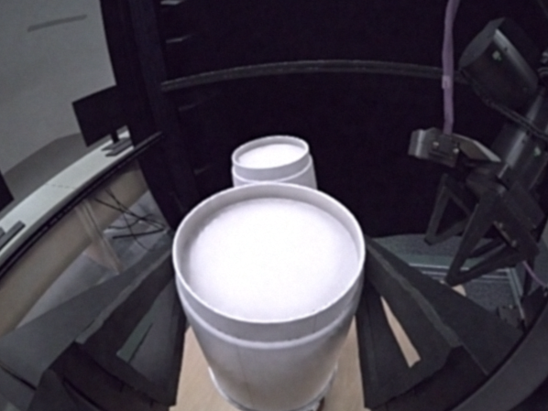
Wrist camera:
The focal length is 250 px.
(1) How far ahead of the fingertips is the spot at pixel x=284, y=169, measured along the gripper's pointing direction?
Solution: 8.0 cm
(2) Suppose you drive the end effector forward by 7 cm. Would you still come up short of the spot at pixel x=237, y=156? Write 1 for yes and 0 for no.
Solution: 1
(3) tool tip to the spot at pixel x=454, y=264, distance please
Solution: 15.3 cm
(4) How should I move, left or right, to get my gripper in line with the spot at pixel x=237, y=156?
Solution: left
